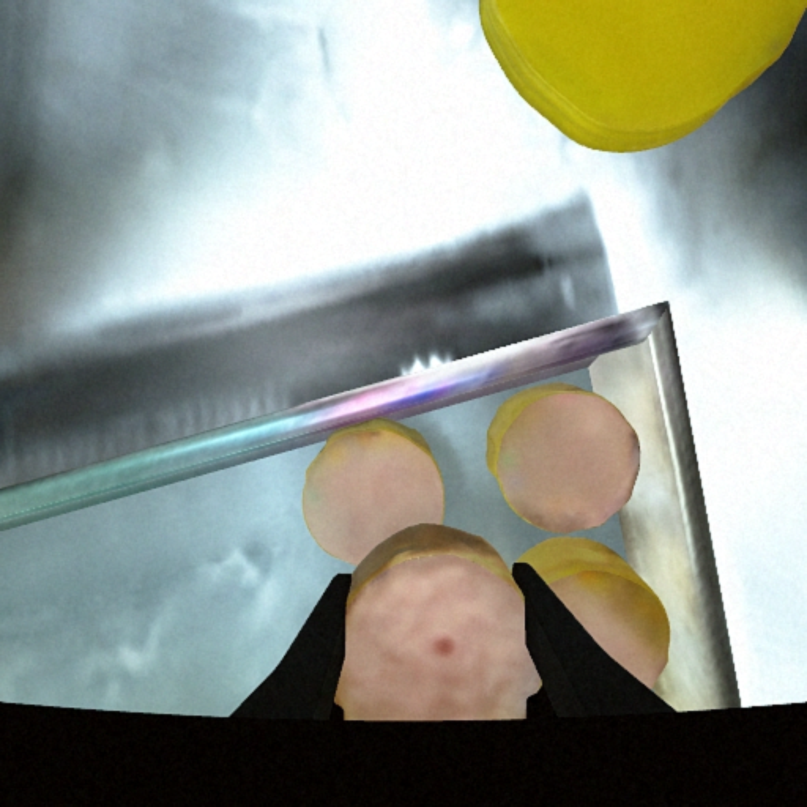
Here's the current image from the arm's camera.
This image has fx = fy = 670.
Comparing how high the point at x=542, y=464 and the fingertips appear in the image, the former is higher.
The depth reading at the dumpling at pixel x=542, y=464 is 0.165 m.
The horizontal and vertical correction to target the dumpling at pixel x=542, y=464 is 0.029 m right and 0.004 m up.
